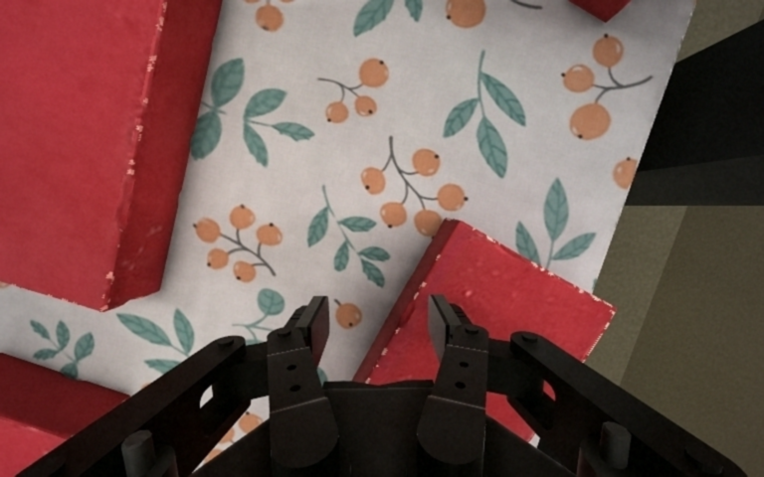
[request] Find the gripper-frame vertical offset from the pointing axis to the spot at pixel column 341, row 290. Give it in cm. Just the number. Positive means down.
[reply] 1.7
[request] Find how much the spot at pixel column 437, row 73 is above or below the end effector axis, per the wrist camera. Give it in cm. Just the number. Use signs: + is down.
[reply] -14.7
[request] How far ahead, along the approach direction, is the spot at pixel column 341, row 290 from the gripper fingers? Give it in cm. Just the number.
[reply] 8.4
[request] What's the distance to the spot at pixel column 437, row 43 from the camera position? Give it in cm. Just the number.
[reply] 21.4
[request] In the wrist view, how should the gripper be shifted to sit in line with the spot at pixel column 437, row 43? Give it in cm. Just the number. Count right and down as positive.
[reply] 4.3, -16.7
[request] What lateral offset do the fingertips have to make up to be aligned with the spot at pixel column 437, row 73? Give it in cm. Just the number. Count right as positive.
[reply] 4.3
